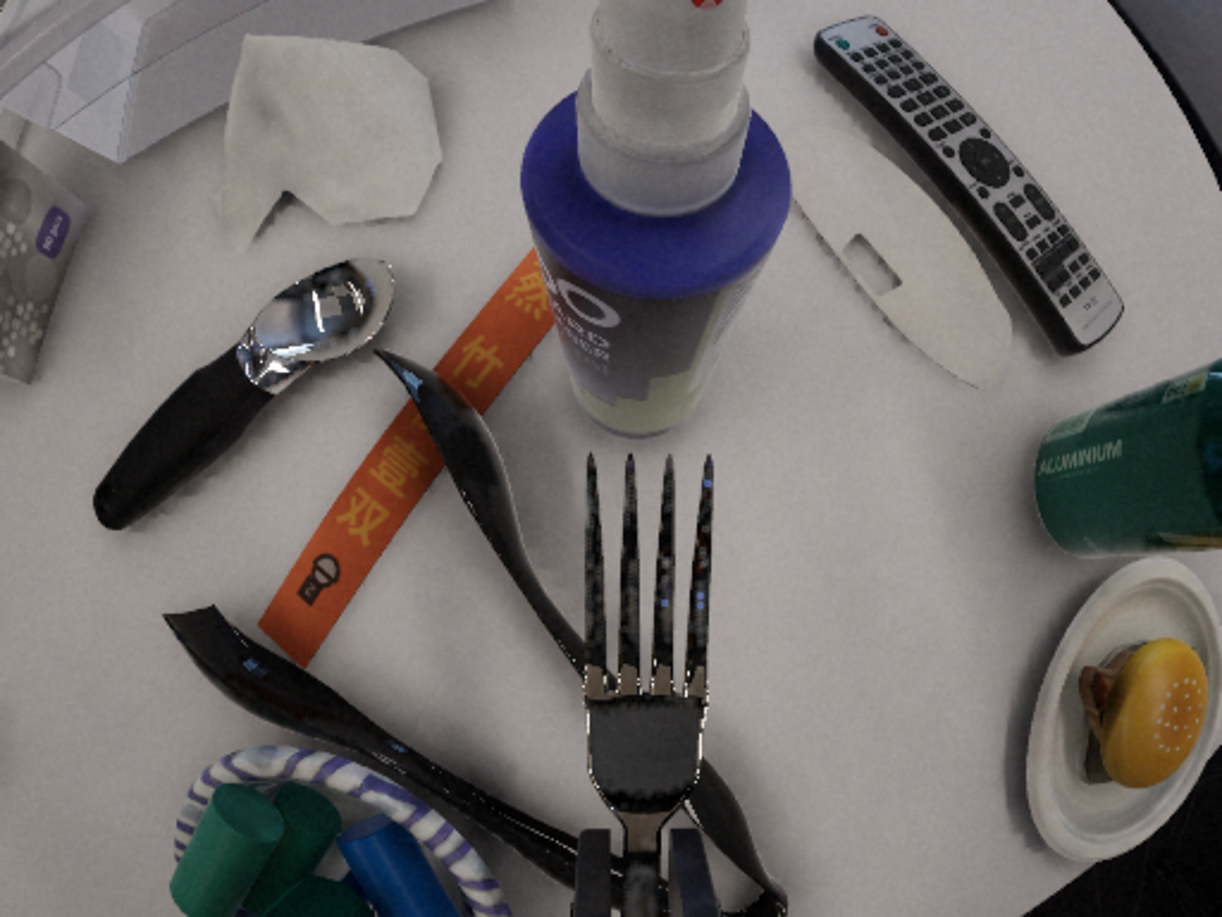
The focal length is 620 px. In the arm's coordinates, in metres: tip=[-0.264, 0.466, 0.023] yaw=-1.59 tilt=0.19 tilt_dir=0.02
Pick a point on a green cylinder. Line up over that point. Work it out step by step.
Green cylinder: at (215, 882)
Spot straight below the gripper: (629, 726)
Gap right in the image: about -0.149 m
Gap up in the image: about -0.061 m
Image right, in the arm's axes = (cos(yaw), sin(yaw)) = (cos(-1.59), sin(-1.59)) = (-0.019, -1.000)
Image up, in the arm's axes = (-sin(yaw), cos(yaw)) = (1.000, -0.019)
Move = gap right * image right + gap up * image up = -0.149 * (-0.019, -1.000) + (-0.061) * (1.000, -0.019) = (-0.058, 0.150) m
New position = tip + move = (-0.264, 0.466) + (-0.058, 0.150) = (-0.322, 0.616) m
Length of the move = sqrt((-0.058)^2 + 0.150^2) = 0.161 m
Lined up to begin with (within 0.02 m)? 0.161 >= 0.02, so no
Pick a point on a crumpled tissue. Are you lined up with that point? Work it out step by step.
Crumpled tissue: at (349, 146)
Spot straight below the gripper: (629, 726)
Gap right in the image: about -0.122 m
Gap up in the image: about 0.238 m
Image right, in the arm's axes = (cos(yaw), sin(yaw)) = (cos(-1.59), sin(-1.59)) = (-0.019, -1.000)
Image up, in the arm's axes = (-sin(yaw), cos(yaw)) = (1.000, -0.019)
Move = gap right * image right + gap up * image up = -0.122 * (-0.019, -1.000) + 0.238 * (1.000, -0.019) = (0.240, 0.117) m
New position = tip + move = (-0.264, 0.466) + (0.240, 0.117) = (-0.024, 0.583) m
Length of the move = sqrt(0.240^2 + 0.117^2) = 0.267 m
Lined up (within 0.02 m)? 0.267 >= 0.02, so no
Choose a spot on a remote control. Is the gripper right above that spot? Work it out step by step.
Remote control: at (1070, 275)
Spot straight below the gripper: (629, 726)
Gap right in the image: about 0.206 m
Gap up in the image: about 0.185 m
Image right, in the arm's axes = (cos(yaw), sin(yaw)) = (cos(-1.59), sin(-1.59)) = (-0.019, -1.000)
Image up, in the arm's axes = (-sin(yaw), cos(yaw)) = (1.000, -0.019)
Move = gap right * image right + gap up * image up = 0.206 * (-0.019, -1.000) + 0.185 * (1.000, -0.019) = (0.181, -0.210) m
New position = tip + move = (-0.264, 0.466) + (0.181, -0.210) = (-0.083, 0.256) m
Length of the move = sqrt(0.181^2 + (-0.210)^2) = 0.277 m
Lined up (within 0.02 m)? 0.277 >= 0.02, so no
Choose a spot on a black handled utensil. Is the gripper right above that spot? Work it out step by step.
Black handled utensil: at (294, 323)
Spot straight below the gripper: (629, 726)
Gap right in the image: about -0.138 m
Gap up in the image: about 0.157 m
Image right, in the arm's axes = (cos(yaw), sin(yaw)) = (cos(-1.59), sin(-1.59)) = (-0.019, -1.000)
Image up, in the arm's axes = (-sin(yaw), cos(yaw)) = (1.000, -0.019)
Move = gap right * image right + gap up * image up = -0.138 * (-0.019, -1.000) + 0.157 * (1.000, -0.019) = (0.160, 0.135) m
New position = tip + move = (-0.264, 0.466) + (0.160, 0.135) = (-0.104, 0.601) m
Length of the move = sqrt(0.160^2 + 0.135^2) = 0.209 m
Lined up (within 0.02 m)? 0.209 >= 0.02, so no
